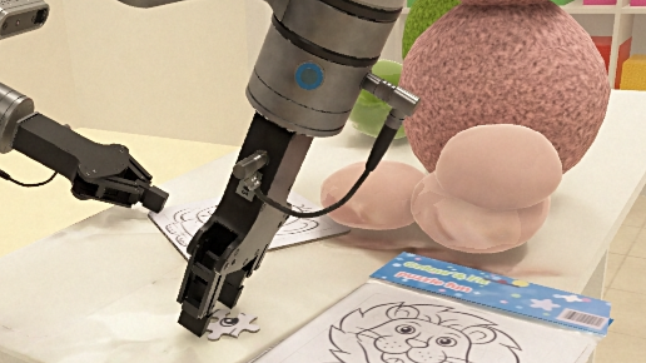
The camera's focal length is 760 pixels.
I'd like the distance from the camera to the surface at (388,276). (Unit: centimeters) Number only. 50.9
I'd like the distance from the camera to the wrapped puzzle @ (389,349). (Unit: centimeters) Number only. 41.8
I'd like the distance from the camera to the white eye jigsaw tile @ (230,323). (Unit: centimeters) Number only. 47.4
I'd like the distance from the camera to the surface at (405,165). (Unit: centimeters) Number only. 62.6
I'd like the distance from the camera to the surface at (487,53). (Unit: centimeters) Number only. 60.4
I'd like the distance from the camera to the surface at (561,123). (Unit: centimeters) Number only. 60.4
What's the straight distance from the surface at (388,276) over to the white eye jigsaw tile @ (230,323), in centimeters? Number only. 11.0
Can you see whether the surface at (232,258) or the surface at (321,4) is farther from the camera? surface at (232,258)
